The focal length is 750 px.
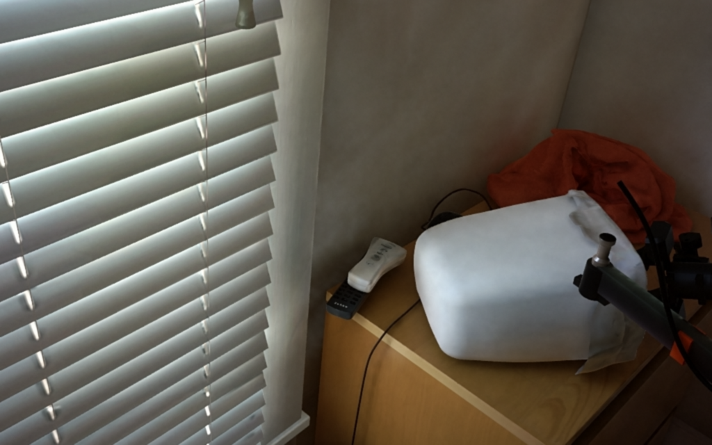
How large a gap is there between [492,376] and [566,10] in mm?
870

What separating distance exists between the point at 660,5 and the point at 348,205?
0.838 meters

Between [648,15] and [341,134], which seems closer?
[341,134]

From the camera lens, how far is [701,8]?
1.532 m

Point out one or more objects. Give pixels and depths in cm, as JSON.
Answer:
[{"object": "black remote", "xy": [350, 299], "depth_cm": 124.2}, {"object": "white remote", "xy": [372, 266], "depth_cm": 127.6}]

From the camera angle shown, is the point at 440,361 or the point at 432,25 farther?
the point at 432,25

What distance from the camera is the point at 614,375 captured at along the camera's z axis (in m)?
1.182

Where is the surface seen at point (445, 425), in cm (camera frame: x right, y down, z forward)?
(14.3, 32.6, 119.7)

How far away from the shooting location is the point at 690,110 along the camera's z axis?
1.620m

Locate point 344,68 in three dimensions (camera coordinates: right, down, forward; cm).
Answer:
(-1.7, -23.2, 112.7)

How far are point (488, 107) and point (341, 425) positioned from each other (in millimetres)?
701

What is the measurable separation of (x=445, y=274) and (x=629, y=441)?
0.683 metres

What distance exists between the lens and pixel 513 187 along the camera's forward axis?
5.167 feet

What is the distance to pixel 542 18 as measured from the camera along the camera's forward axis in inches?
60.97

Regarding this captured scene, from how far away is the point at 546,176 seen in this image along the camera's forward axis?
5.123ft

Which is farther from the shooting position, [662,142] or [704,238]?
[662,142]

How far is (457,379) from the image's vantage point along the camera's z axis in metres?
1.143

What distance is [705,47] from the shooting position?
61.14 inches
